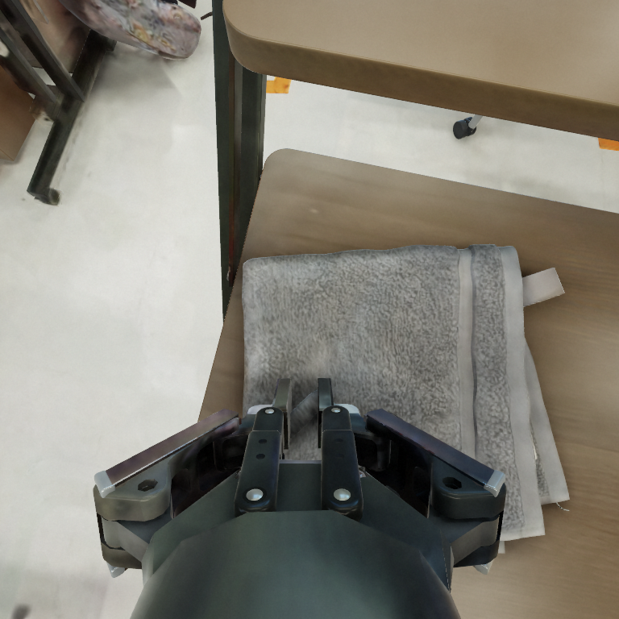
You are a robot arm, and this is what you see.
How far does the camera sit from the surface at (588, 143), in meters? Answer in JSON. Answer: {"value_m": 1.118}
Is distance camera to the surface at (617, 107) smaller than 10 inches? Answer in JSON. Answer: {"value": true}
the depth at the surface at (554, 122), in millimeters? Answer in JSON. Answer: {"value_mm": 144}
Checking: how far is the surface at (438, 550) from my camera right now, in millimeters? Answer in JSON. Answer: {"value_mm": 97}
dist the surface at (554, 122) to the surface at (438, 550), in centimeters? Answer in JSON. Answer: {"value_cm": 15.6}
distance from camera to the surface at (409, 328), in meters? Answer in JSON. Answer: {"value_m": 0.219}
